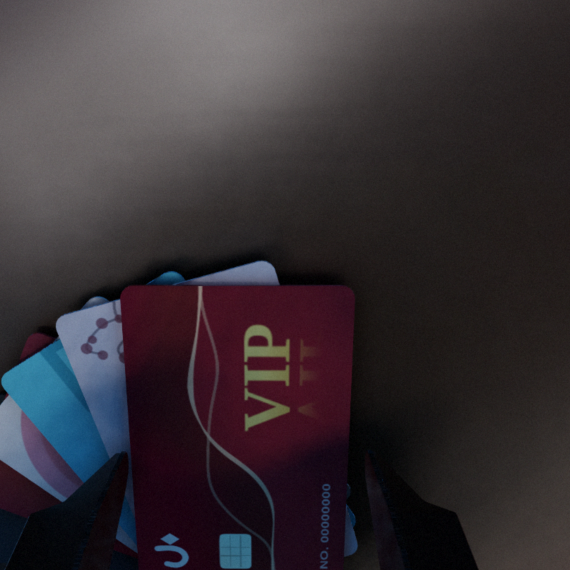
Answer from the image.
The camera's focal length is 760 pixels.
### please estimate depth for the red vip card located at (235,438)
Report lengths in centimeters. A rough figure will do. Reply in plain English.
Roughly 19 cm from the viewpoint.

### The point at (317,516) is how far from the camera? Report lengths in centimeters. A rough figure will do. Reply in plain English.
20 cm or so.

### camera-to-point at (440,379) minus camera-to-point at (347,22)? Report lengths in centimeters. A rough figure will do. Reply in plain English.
by 3 cm

